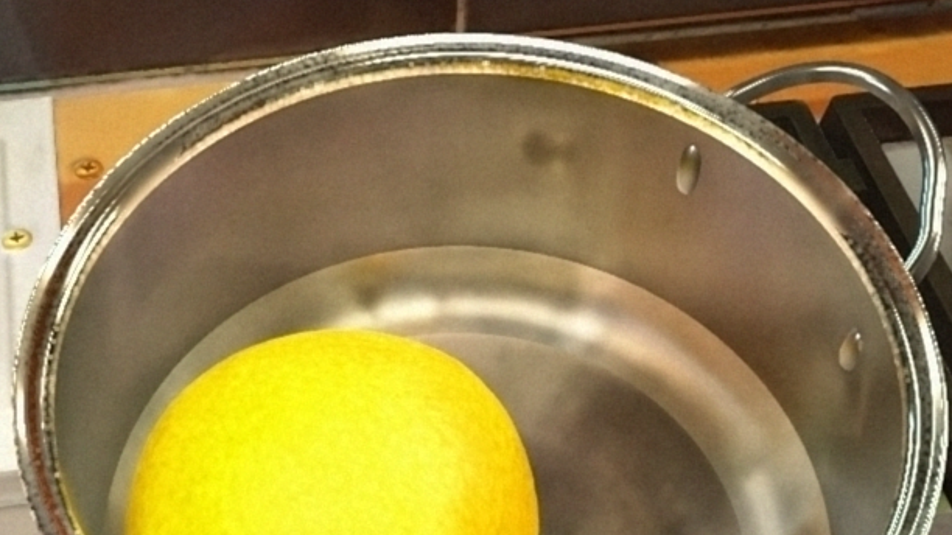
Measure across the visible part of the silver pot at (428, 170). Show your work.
Real size ≈ 12.3 cm
Edges: (11, 398), (934, 512)
Size in the image = √((934 - 11)² + (512 - 398)²) = 930 px
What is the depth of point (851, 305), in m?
0.245
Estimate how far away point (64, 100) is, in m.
0.406
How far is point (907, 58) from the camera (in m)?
0.424
